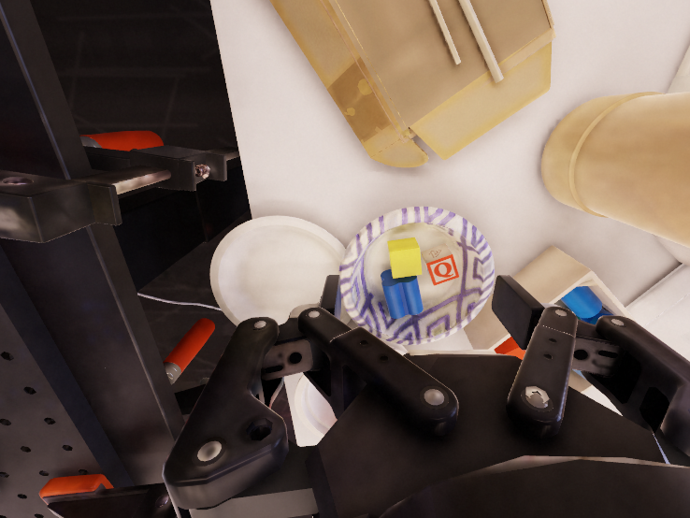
Let me know the depth of the tan water bottle at [671, 165].
Answer: approx. 14.2 centimeters
Let me know the depth of the yellow block at [407, 257].
Answer: approx. 27.8 centimeters
Estimate the real-world distance between the chopstick at [482, 41] and the blue block at [410, 299].
Answer: approx. 21.1 centimeters
If I drew a straight line from the yellow block at [407, 257] to the tan water bottle at [671, 165], how long would it be?
Answer: approx. 18.5 centimeters
Which has the larger depth value, the point at [564, 88] or the chopstick at [482, 41]?
Answer: the point at [564, 88]
I'm trying to figure out how much farther back the point at [184, 57] is than the point at [239, 488]. Any idea?
Answer: approx. 85.0 centimeters
When you look at this photo, can you tell me which of the two, the point at [125, 309] or the blue block at [410, 299], is positioned farther away from the camera that took it?
Answer: the blue block at [410, 299]
